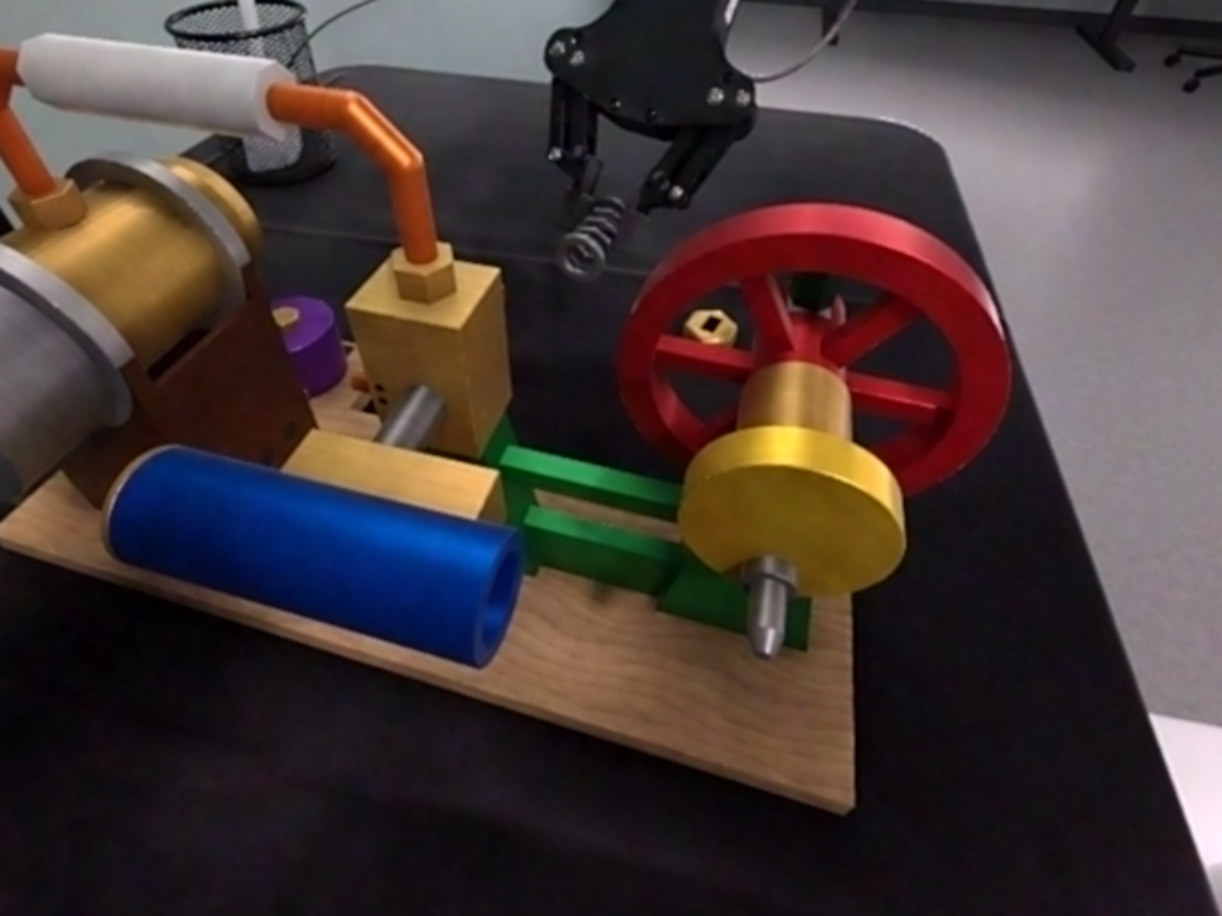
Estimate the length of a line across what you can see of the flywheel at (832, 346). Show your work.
True size ~ 9.3 cm
Opposite edges: (628, 323), (1010, 367)
Size in pixels = sqrt((1010 - 628)**2 + (367 - 323)**2) = 385 px
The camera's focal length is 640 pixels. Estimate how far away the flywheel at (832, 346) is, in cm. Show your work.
Depth = focal length * true size / size in pixels = 640 * 9.3 / 385 = 15.5 cm
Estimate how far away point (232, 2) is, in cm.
44.7
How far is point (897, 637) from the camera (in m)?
0.229
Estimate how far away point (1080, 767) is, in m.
0.200
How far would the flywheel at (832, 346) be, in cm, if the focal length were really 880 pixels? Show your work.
Depth = focal length * true size / size in pixels = 880 * 9.3 / 385 = 21.3 cm
